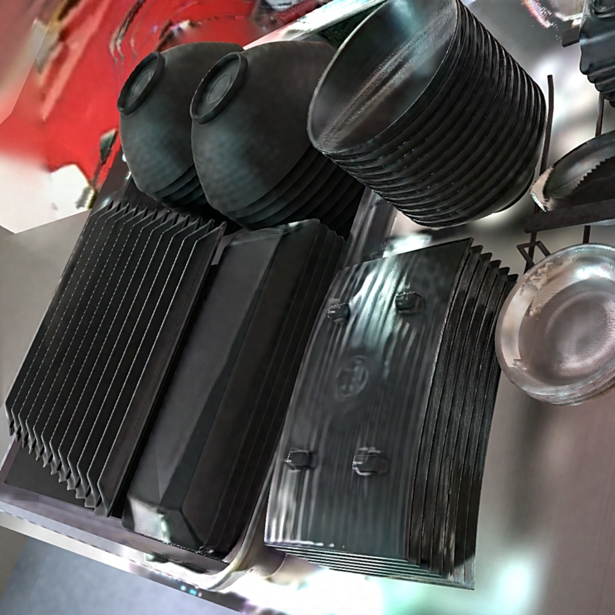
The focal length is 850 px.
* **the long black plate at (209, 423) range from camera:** 64cm
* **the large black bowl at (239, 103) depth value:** 71cm
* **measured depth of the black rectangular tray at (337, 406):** 55cm
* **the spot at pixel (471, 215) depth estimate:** 59cm
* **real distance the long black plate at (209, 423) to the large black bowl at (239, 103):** 27cm
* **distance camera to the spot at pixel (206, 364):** 69cm
